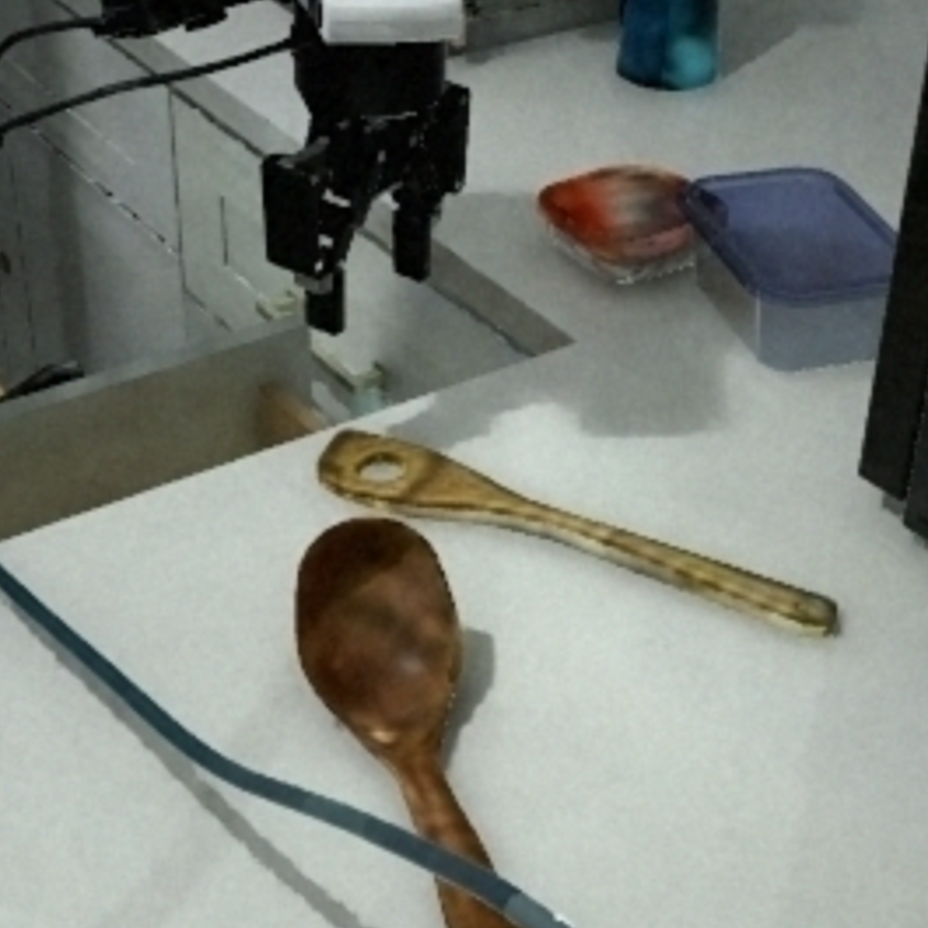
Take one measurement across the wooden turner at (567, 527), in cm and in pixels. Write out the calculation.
Real size ≈ 29.2 cm
Edge pixels: (322, 454), (836, 608)
Size in the image = √((836 − 322)² + (608 − 454)²) = 537 px
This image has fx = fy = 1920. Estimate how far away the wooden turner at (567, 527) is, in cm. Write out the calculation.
Depth = focal length × real size / size in the image = 1920 × 29.2 / 537 = 104.4 cm
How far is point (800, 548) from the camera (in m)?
1.007
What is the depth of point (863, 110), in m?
1.468
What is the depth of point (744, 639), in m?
0.944
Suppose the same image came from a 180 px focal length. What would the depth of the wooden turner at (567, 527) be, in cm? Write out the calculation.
Depth = focal length × real size / size in the image = 180 × 29.2 / 537 = 9.8 cm
